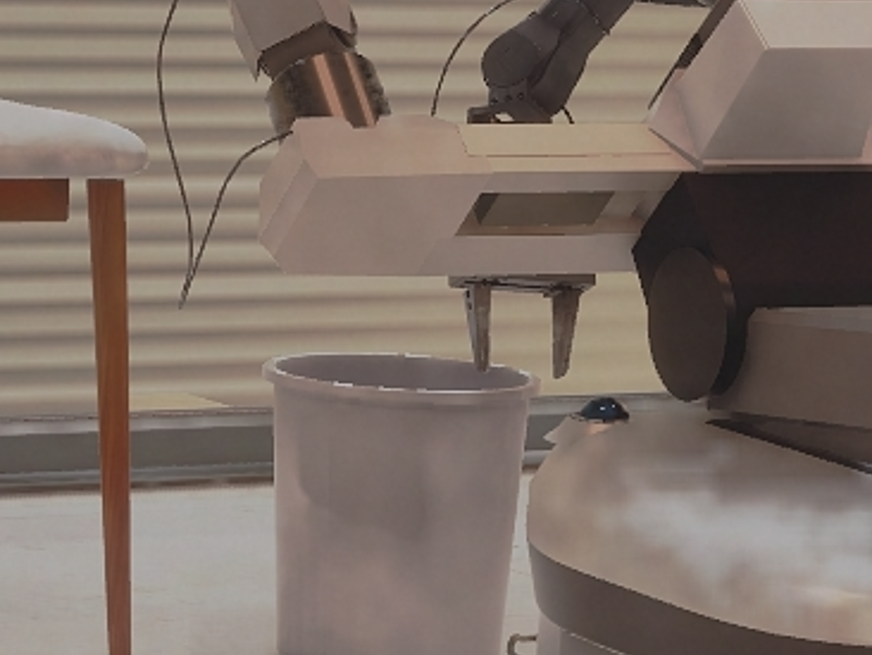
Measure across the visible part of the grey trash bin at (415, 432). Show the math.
Physical size: about 19.7 cm
Opposite edges: (274, 516), (517, 516)
Apparent size = 517 - 274 = 243 px
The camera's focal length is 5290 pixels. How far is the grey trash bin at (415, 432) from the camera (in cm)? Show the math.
Depth = focal length * physical size / apparent size = 5290 * 19.7 / 243 = 428.9 cm
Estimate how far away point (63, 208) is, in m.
4.197
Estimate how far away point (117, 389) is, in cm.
421.3
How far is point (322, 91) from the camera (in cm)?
382.0
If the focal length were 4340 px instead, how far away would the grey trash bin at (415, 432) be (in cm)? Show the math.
Depth = focal length * physical size / apparent size = 4340 * 19.7 / 243 = 351.8 cm
